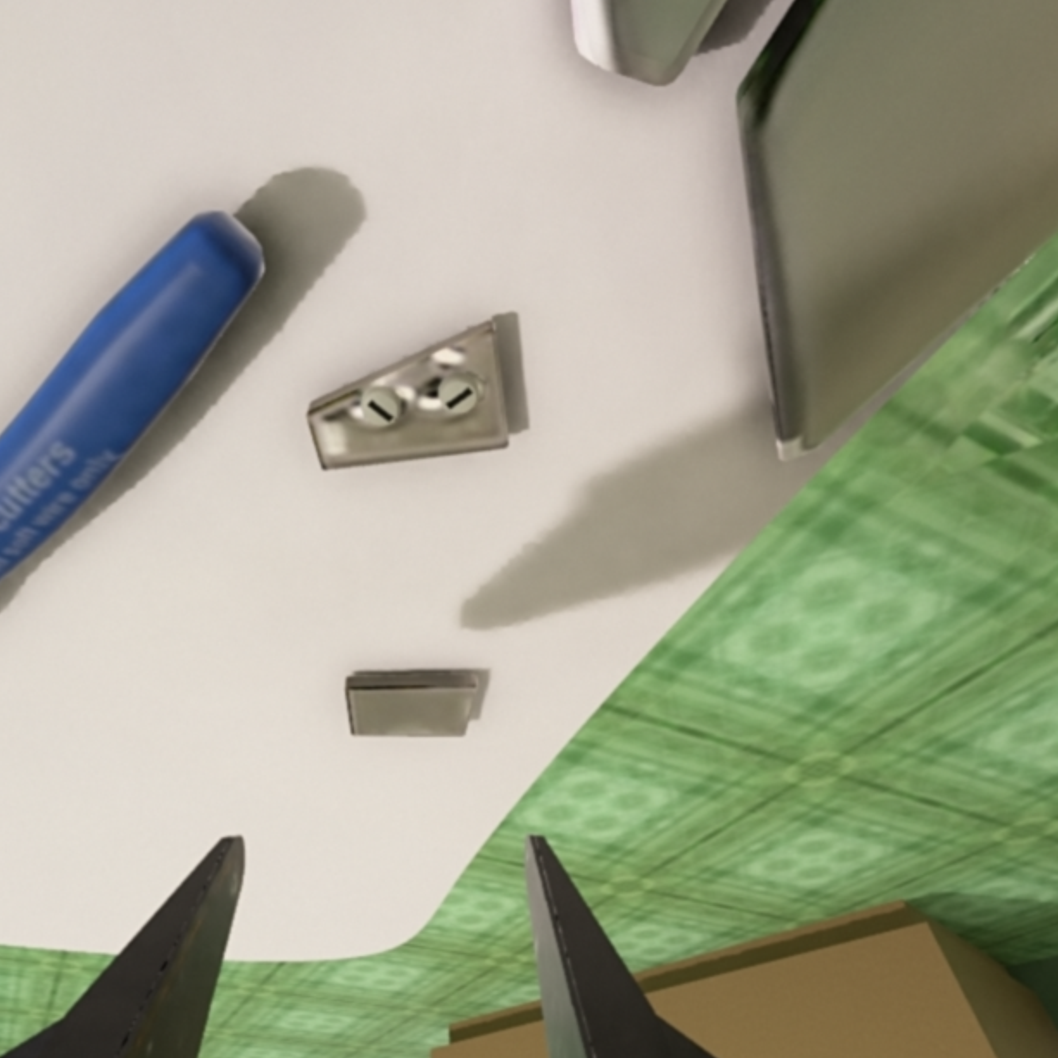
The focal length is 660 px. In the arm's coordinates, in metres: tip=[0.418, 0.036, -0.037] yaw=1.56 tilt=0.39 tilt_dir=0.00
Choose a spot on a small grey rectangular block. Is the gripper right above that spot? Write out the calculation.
Small grey rectangular block: at (411, 694)
Where the gripper would land: (395, 648)
Gap right in the picture ≈ 0.003 m
Gap up in the picture ≈ -0.008 m
Picture right, in the arm's axes = (cos(yaw), sin(yaw)) = (cos(1.56), sin(1.56)) = (0.011, 1.000)
Picture up, in the arm's axes = (-sin(yaw), cos(yaw)) = (-1.000, 0.011)
Move = gap right * picture right + gap up * picture up = 0.003 * (0.011, 1.000) + (-0.008) * (-1.000, 0.011) = (0.008, 0.003) m
Goal = tip + move = (0.418, 0.036) + (0.008, 0.003) = (0.426, 0.039) m
Distance to move = sqrt(0.008^2 + 0.003^2) = 0.009 m
Lined up (within 0.02 m)? 0.009 < 0.02, so yes
